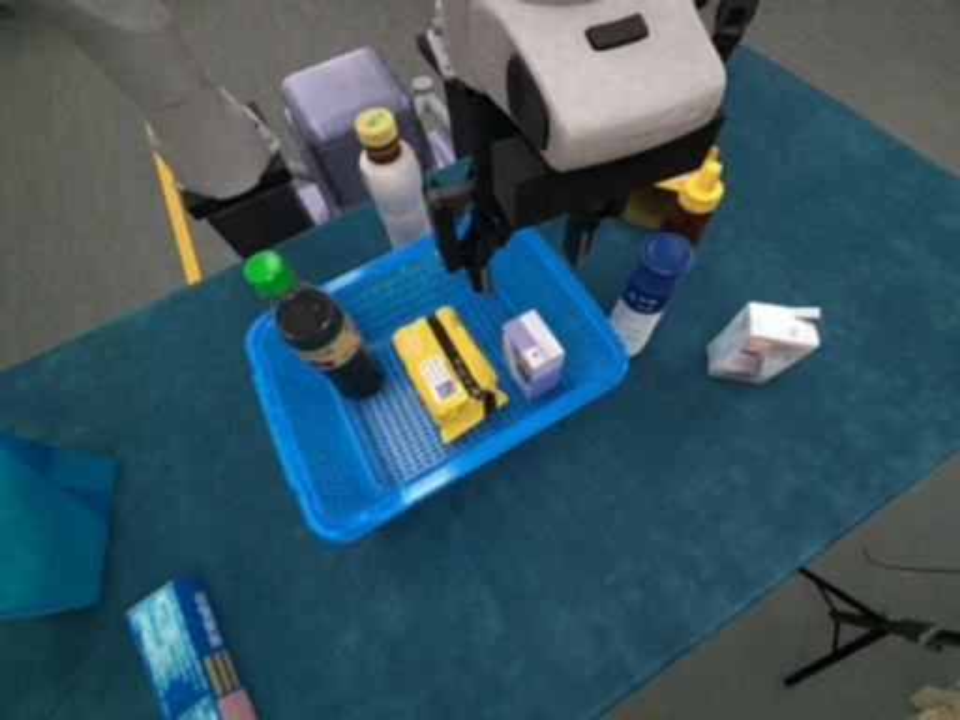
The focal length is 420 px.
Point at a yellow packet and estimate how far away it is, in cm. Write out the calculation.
Pixel: (458, 374)
Edges: (421, 316), (477, 423)
Apparent size = √((477 − 421)² + (423 − 316)²) = 121 px
Real size ≈ 14.6 cm
Distance = focal length × real size / apparent size = 420 × 14.6 / 121 = 50.7 cm
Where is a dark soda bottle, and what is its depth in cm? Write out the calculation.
Pixel: (306, 327)
Edges: (299, 356), (349, 318)
Apparent size = √((349 − 299)² + (356 − 318)²) = 63 px
Real size ≈ 5.8 cm
Distance = focal length × real size / apparent size = 420 × 5.8 / 63 = 38.7 cm
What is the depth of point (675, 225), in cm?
47.8
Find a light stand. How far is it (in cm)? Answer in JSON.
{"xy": [915, 634], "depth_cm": 72.2}
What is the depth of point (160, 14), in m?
0.512
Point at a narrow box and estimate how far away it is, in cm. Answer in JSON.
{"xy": [171, 632], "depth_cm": 40.6}
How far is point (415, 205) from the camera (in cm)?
49.9
